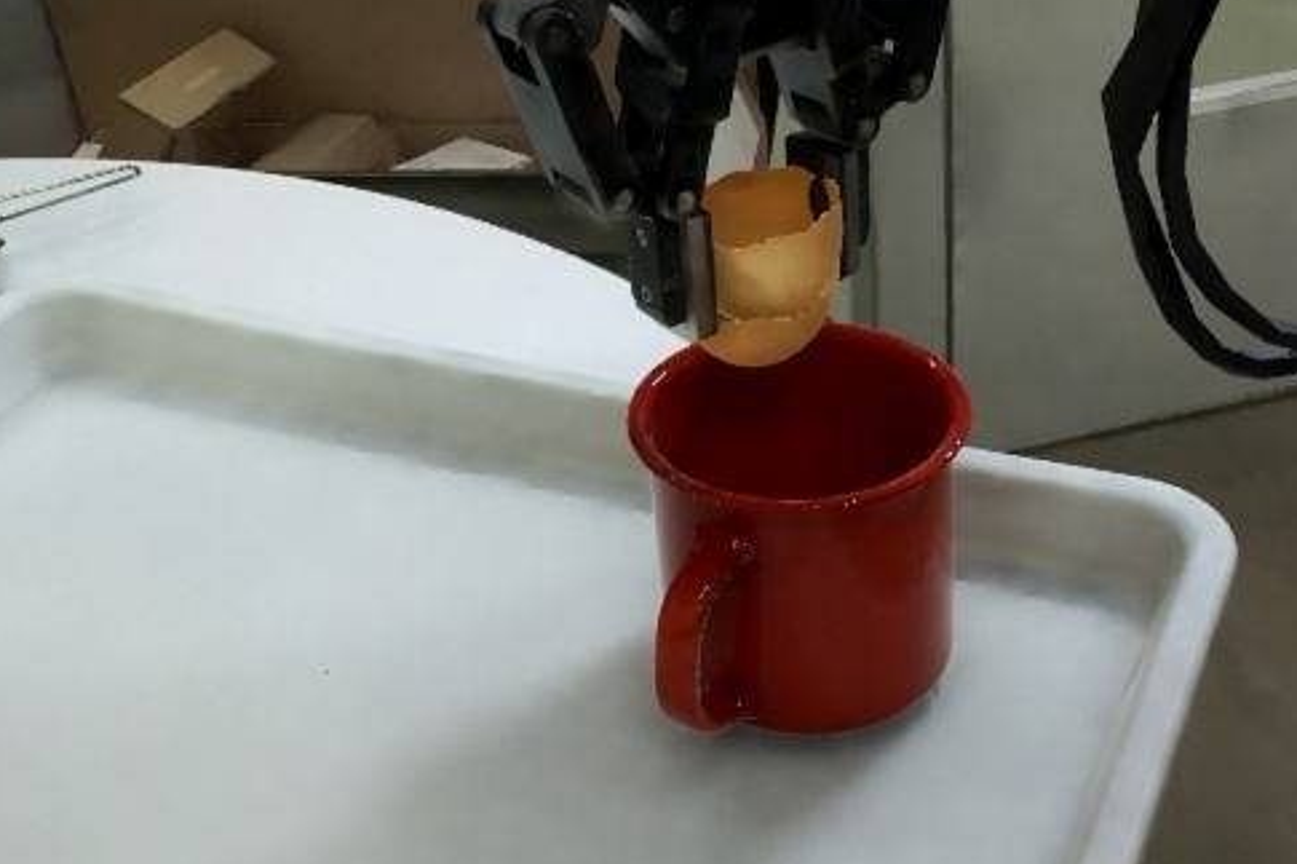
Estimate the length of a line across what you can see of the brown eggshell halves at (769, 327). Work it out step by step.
Real span ≈ 3.4 cm
Opposite edges: (709, 352), (831, 303)
Span in the image = √((831 - 709)² + (352 - 303)²) = 131 px
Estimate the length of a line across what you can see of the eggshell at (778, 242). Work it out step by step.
Real span ≈ 3.4 cm
Opposite edges: (714, 249), (841, 236)
Span in the image = √((841 - 714)² + (249 - 236)²) = 128 px
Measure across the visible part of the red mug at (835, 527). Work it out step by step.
Real span ≈ 7.9 cm
Opposite edges: (658, 547), (954, 514)
Span in the image = √((954 - 658)² + (547 - 514)²) = 298 px
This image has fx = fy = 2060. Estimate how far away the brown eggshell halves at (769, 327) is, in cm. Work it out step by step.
Depth = focal length · real span / span in the image = 2060 · 3.4 / 131 = 53.5 cm
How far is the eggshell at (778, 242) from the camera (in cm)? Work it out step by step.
Depth = focal length · real span / span in the image = 2060 · 3.4 / 128 = 54.7 cm
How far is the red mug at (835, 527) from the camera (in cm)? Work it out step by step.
Depth = focal length · real span / span in the image = 2060 · 7.9 / 298 = 54.6 cm
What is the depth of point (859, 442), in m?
0.600
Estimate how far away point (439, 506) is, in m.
0.673
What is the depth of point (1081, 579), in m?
0.607
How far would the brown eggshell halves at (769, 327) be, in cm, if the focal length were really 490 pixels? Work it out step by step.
Depth = focal length · real span / span in the image = 490 · 3.4 / 131 = 12.7 cm
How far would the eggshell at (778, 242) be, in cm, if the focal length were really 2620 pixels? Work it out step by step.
Depth = focal length · real span / span in the image = 2620 · 3.4 / 128 = 69.6 cm
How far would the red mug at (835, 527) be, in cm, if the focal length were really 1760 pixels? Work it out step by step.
Depth = focal length · real span / span in the image = 1760 · 7.9 / 298 = 46.7 cm
